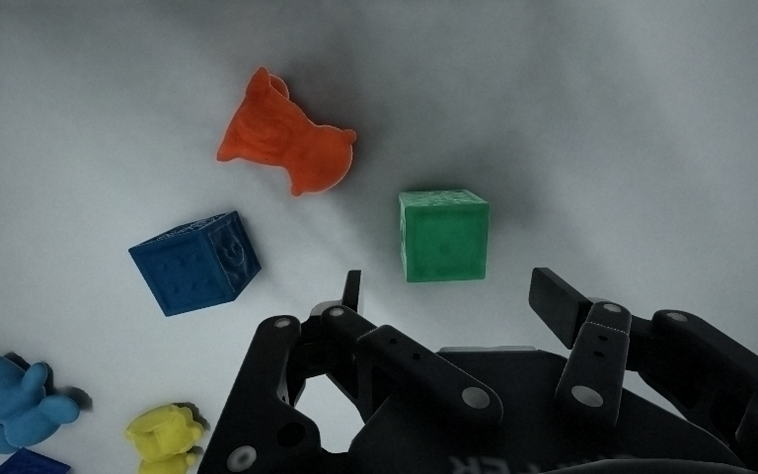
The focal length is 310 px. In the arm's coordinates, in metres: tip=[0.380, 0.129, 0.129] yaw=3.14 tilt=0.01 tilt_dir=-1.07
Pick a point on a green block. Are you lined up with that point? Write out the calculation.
Green block: pixel (462, 219)
Spot straight below the gripper: (430, 250)
Gap right in the picture ≈ 0.020 m
Gap up in the picture ≈ 0.020 m
Picture right, in the arm's axes = (cos(yaw), sin(yaw)) = (cos(3.14), sin(3.14)) = (-1.000, 0.002)
Picture up, in the arm's axes = (-sin(yaw), cos(yaw)) = (-0.002, -1.000)
Move = gap right × picture right + gap up × picture up = 0.020 × (-1.000, 0.002) + 0.020 × (-0.002, -1.000) = (-0.020, -0.020) m
Target = tip + move = (0.380, 0.129) + (-0.020, -0.020) = (0.360, 0.109) m
Length of the move = √((-0.020)² + (-0.020)²) = 0.028 m
Lined up (within 0.02 m)? 0.028 ≥ 0.02, so no
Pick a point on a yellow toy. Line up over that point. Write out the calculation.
Yellow toy: pixel (156, 446)
Spot straight below the gripper: (430, 250)
Gap right in the picture ≈ -0.248 m
Gap up in the picture ≈ -0.206 m
Picture right, in the arm's axes = (cos(yaw), sin(yaw)) = (cos(3.14), sin(3.14)) = (-1.000, 0.002)
Picture up, in the arm's axes = (-sin(yaw), cos(yaw)) = (-0.002, -1.000)
Move = gap right × picture right + gap up × picture up = -0.248 × (-1.000, 0.002) + (-0.206) × (-0.002, -1.000) = (0.248, 0.206) m
Target = tip + move = (0.380, 0.129) + (0.248, 0.206) = (0.628, 0.335) m
Length of the move = √(0.248² + 0.206²) = 0.322 m
Lined up before the move (within 0.02 m)? 0.322 ≥ 0.02, so no
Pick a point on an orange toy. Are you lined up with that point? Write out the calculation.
Orange toy: pixel (263, 126)
Spot straight below the gripper: (430, 250)
Gap right in the picture ≈ -0.106 m
Gap up in the picture ≈ 0.079 m
Picture right, in the arm's axes = (cos(yaw), sin(yaw)) = (cos(3.14), sin(3.14)) = (-1.000, 0.002)
Picture up, in the arm's axes = (-sin(yaw), cos(yaw)) = (-0.002, -1.000)
Move = gap right × picture right + gap up × picture up = -0.106 × (-1.000, 0.002) + 0.079 × (-0.002, -1.000) = (0.106, -0.079) m
Target = tip + move = (0.380, 0.129) + (0.106, -0.079) = (0.486, 0.050) m
Length of the move = √(0.106² + (-0.079)²) = 0.132 m
Lined up (within 0.02 m)? 0.132 ≥ 0.02, so no
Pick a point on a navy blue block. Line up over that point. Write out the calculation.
Navy blue block: pixel (194, 267)
Spot straight below the gripper: (430, 250)
Gap right in the picture ≈ -0.160 m
Gap up in the picture ≈ -0.011 m
Picture right, in the arm's axes = (cos(yaw), sin(yaw)) = (cos(3.14), sin(3.14)) = (-1.000, 0.002)
Picture up, in the arm's axes = (-sin(yaw), cos(yaw)) = (-0.002, -1.000)
Move = gap right × picture right + gap up × picture up = -0.160 × (-1.000, 0.002) + (-0.011) × (-0.002, -1.000) = (0.160, 0.011) m
Target = tip + move = (0.380, 0.129) + (0.160, 0.011) = (0.540, 0.140) m
Length of the move = √(0.160² + 0.011²) = 0.160 m
Lined up before the move (within 0.02 m)? 0.160 ≥ 0.02, so no
